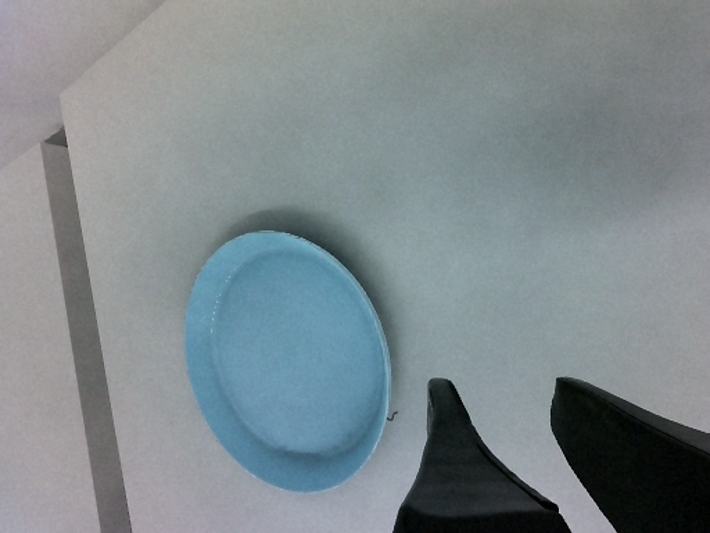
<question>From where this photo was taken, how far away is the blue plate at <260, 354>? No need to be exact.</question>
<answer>~27 cm.</answer>
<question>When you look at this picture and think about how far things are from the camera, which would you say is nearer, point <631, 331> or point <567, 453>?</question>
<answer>Point <567, 453>.</answer>
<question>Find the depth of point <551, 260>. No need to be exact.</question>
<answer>~18 cm.</answer>
